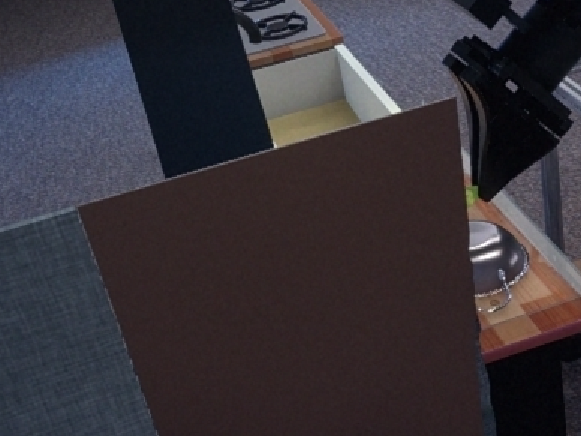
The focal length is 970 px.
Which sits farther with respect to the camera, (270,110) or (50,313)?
(270,110)

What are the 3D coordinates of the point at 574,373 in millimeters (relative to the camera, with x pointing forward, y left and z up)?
(1451, -426, -234)

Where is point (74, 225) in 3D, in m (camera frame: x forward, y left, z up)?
(0.549, 0.119, -0.004)

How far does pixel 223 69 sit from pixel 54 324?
7.61 inches

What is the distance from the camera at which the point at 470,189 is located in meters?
0.802

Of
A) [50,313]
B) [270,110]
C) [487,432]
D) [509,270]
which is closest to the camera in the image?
[50,313]

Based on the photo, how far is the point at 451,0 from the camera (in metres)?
0.713

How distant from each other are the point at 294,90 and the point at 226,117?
0.731m

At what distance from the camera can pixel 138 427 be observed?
0.636 m

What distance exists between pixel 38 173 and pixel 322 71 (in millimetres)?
1250

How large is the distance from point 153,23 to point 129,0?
2.0cm

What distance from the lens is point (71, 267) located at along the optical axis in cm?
56.2

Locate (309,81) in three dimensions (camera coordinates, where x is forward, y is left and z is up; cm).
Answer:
(137.4, -2.6, 19.3)

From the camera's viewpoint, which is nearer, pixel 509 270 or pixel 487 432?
pixel 487 432

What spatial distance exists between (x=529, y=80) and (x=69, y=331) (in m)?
0.383

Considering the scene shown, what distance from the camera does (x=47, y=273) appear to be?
0.560 m

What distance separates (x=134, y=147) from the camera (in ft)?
8.027

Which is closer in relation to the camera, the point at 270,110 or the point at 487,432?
the point at 487,432

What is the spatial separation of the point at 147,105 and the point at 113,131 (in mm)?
1961

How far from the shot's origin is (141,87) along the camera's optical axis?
63.2 cm

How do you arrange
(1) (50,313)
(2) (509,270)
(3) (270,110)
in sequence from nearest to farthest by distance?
(1) (50,313) → (2) (509,270) → (3) (270,110)

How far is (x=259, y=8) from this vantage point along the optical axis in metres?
1.513

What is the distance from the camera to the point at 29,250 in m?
0.550
